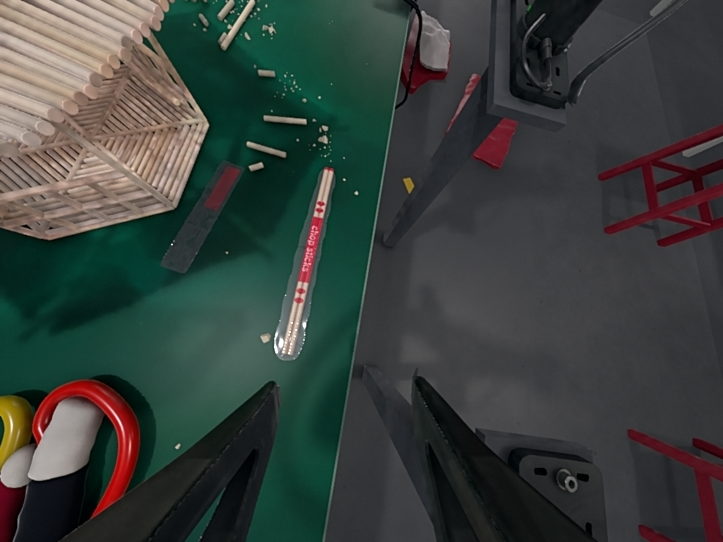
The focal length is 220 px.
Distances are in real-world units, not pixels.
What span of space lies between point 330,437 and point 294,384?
49mm

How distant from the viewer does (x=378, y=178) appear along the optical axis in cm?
22.3

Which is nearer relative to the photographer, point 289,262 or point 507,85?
point 289,262

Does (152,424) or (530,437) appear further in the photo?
(530,437)

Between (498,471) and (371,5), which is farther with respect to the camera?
(371,5)

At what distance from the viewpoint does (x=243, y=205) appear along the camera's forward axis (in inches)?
7.82

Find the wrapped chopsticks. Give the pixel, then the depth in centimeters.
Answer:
[306, 276], 18.7 centimeters

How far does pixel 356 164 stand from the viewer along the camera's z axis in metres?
0.22

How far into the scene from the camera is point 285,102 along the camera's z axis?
229 millimetres

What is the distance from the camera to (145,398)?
0.16m

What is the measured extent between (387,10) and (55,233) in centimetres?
42.7

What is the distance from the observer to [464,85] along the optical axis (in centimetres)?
127.3

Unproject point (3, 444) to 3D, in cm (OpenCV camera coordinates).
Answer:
(-21.7, 10.5, 13.1)

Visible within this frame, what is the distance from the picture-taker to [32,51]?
0.08 m

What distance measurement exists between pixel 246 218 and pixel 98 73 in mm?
118

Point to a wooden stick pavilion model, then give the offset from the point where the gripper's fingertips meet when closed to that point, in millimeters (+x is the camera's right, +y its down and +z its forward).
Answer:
(66, 49), offset (-101, -127, -6)

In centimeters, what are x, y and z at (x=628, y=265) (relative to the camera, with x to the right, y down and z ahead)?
(141.1, -3.2, 114.1)

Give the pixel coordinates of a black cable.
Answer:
[416, 8]

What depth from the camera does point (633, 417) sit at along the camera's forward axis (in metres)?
0.96

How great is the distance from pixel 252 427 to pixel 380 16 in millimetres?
432
